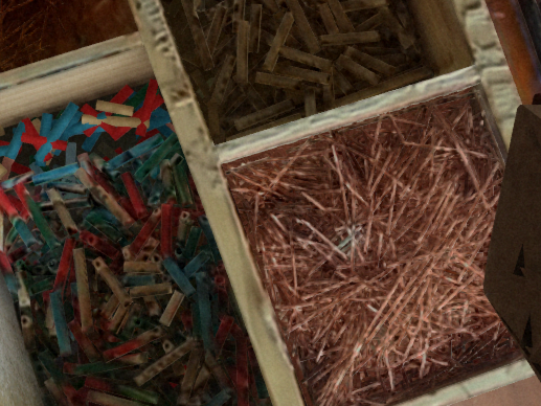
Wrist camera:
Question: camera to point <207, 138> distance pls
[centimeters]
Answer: about 15.5 cm

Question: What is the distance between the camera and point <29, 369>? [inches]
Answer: about 7.1 in

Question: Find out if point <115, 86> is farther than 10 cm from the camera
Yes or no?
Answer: yes

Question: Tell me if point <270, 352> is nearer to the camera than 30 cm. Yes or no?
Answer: yes

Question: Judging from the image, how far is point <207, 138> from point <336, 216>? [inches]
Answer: about 1.4 in

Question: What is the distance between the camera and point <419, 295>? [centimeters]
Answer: about 15.9 cm

